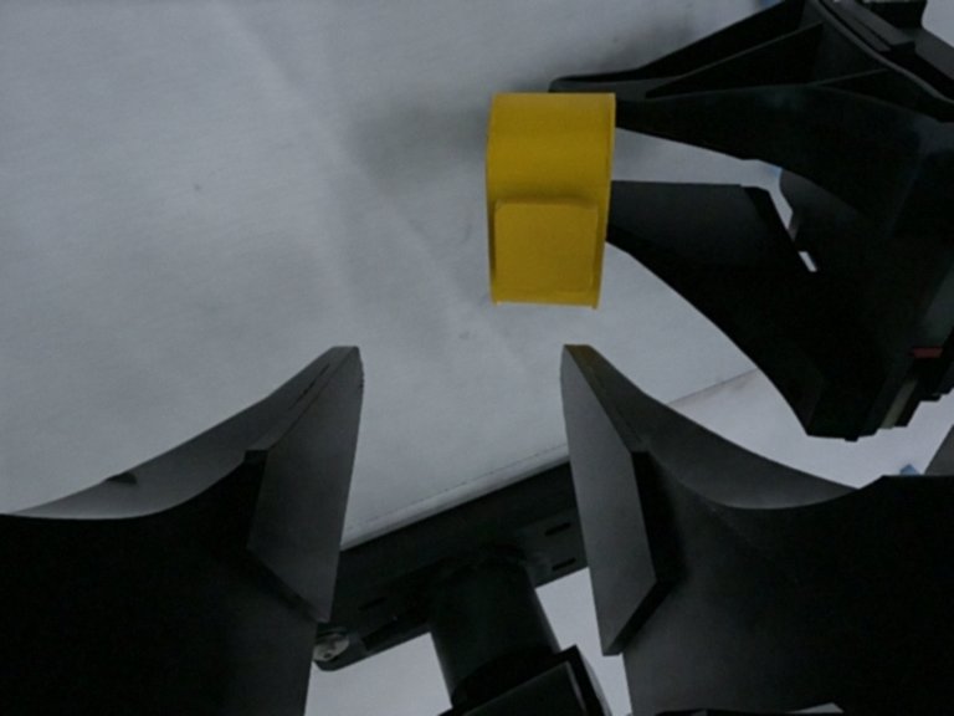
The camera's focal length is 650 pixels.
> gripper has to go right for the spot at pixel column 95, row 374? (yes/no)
No
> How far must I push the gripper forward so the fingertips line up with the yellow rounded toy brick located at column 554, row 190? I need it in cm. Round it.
It's 4cm.
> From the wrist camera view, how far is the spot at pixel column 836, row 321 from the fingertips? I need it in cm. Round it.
Approximately 11cm.
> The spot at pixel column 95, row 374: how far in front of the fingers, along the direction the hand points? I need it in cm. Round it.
Approximately 5cm.
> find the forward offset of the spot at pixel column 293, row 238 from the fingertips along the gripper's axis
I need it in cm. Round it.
That'd be 8cm.
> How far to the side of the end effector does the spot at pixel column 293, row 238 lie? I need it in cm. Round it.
Probably 6cm left.
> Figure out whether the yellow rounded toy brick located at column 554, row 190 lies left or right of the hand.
Right, that's it.
